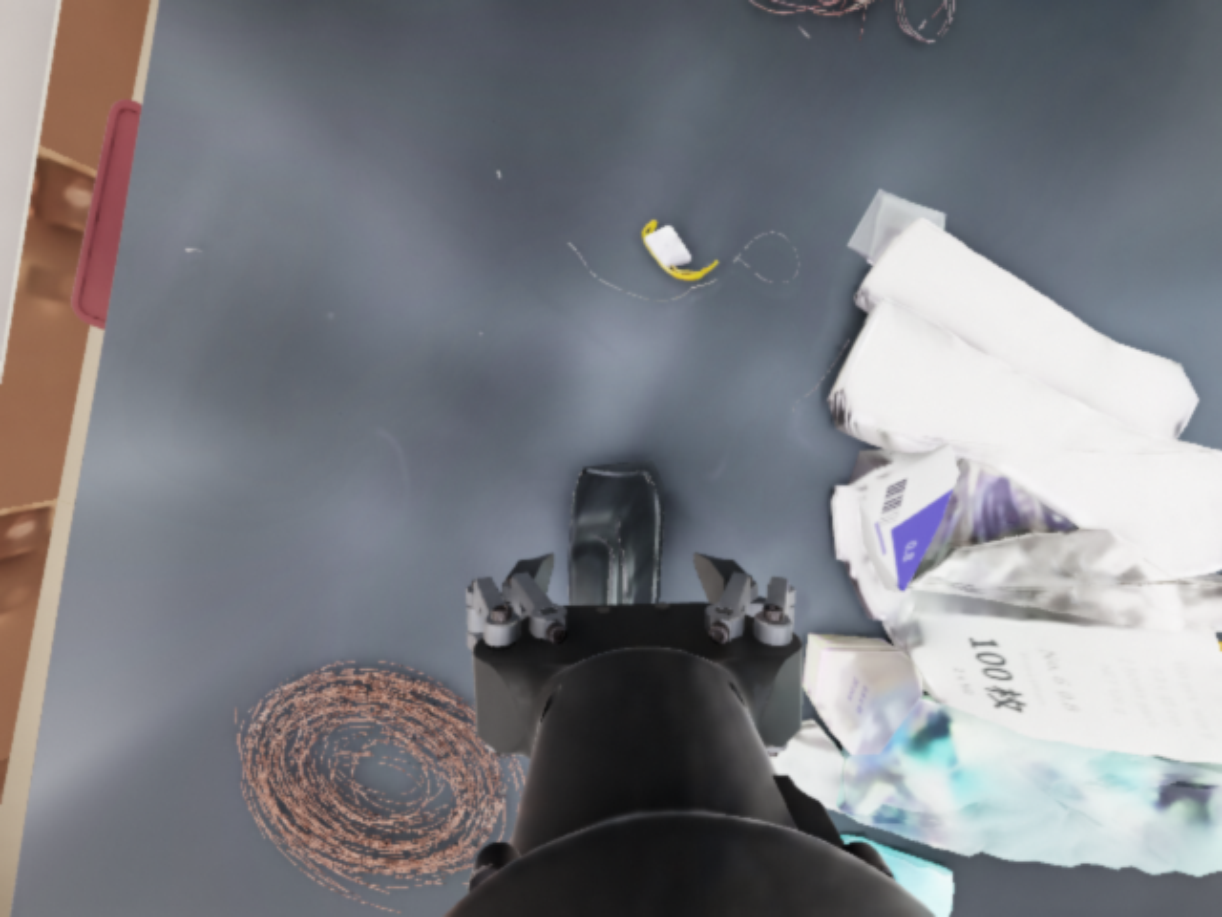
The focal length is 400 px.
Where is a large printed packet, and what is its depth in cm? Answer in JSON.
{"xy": [1106, 692], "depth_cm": 26.2}
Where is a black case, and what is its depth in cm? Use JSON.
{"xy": [611, 560], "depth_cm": 24.2}
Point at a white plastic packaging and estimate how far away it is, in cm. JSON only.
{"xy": [862, 581], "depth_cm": 26.2}
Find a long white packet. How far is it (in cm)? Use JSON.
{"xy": [936, 375], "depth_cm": 22.8}
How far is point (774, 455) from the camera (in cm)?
25.9
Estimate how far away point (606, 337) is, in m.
0.246
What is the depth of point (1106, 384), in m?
0.243
